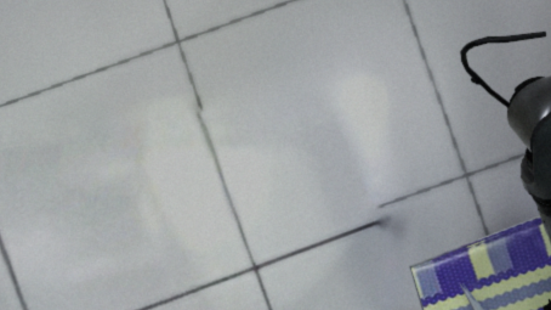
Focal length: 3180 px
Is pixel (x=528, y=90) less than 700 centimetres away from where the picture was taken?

Yes

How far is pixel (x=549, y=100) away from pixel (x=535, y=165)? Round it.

7 centimetres

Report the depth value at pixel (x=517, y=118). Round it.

312 centimetres

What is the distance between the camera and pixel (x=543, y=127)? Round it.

310 centimetres

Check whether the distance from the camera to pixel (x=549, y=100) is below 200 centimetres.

No

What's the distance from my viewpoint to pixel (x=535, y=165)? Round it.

312 centimetres

